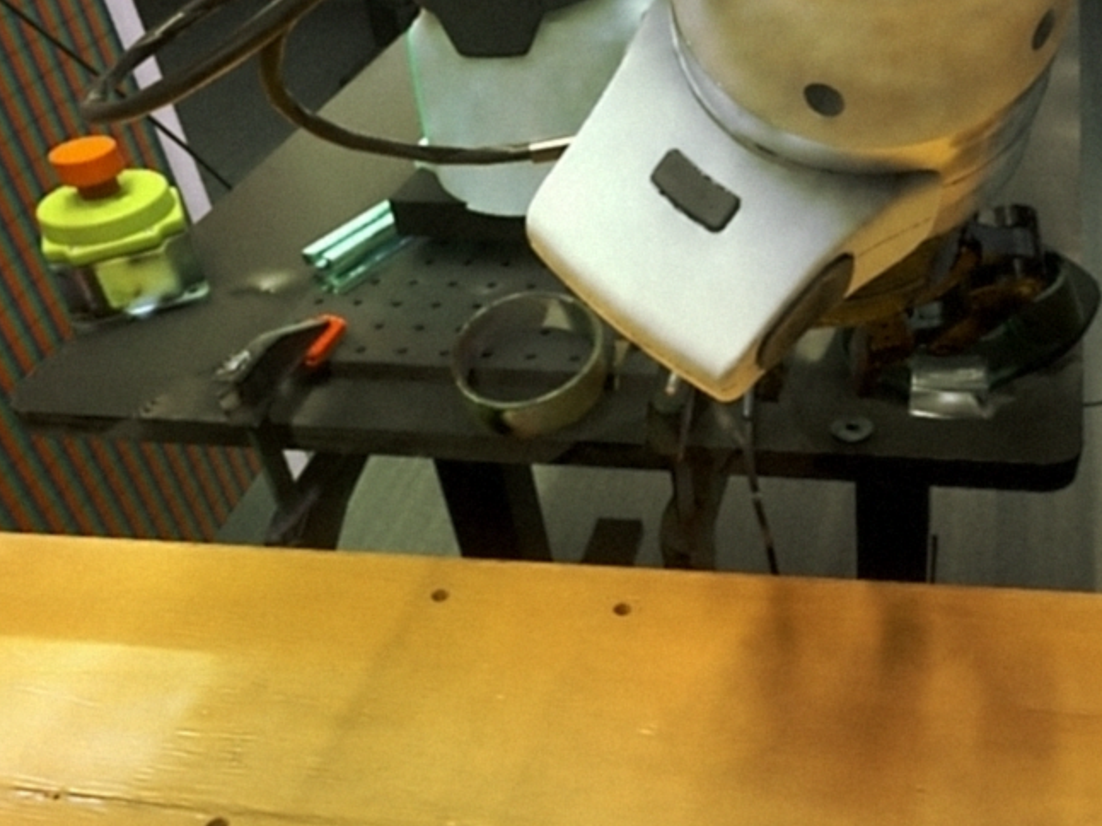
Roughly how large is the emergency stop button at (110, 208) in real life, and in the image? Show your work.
Physical span ≈ 11.1 cm
Edges: (92, 137), (140, 320)
Span in the image = √((140 − 92)² + (320 − 137)²) = 189 px
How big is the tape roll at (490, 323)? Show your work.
Physical span ≈ 7.9 cm
Edges: (454, 378), (603, 349)
Span in the image = √((603 − 454)² + (378 − 349)²) = 152 px
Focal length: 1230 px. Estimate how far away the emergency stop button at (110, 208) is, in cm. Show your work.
Depth = focal length × physical span / span in the image = 1230 × 11.1 / 189 = 72.2 cm
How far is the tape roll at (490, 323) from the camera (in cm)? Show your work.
Depth = focal length × physical span / span in the image = 1230 × 7.9 / 152 = 63.9 cm
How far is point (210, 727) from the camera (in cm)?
47.6
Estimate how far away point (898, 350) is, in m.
0.434
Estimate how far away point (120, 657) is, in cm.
51.1
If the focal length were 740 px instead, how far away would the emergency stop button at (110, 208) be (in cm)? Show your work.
Depth = focal length × physical span / span in the image = 740 × 11.1 / 189 = 43.5 cm
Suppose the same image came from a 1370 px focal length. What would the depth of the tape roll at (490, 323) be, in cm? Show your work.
Depth = focal length × physical span / span in the image = 1370 × 7.9 / 152 = 71.2 cm
